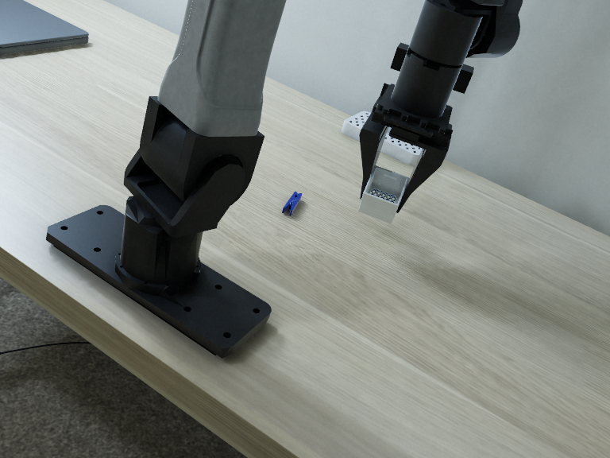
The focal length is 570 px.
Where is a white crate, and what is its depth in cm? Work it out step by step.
Location: (395, 181)
Opposite edges: (374, 217), (391, 170)
Span in pixels = √((391 - 374)² + (217 - 170)²) = 50 px
Physical span ≈ 5.4 cm
Distance = focal length · physical span / span in pixels = 570 · 5.4 / 50 = 61.6 cm
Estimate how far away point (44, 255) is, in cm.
48.7
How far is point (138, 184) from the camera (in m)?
0.455
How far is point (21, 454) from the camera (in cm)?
109.4
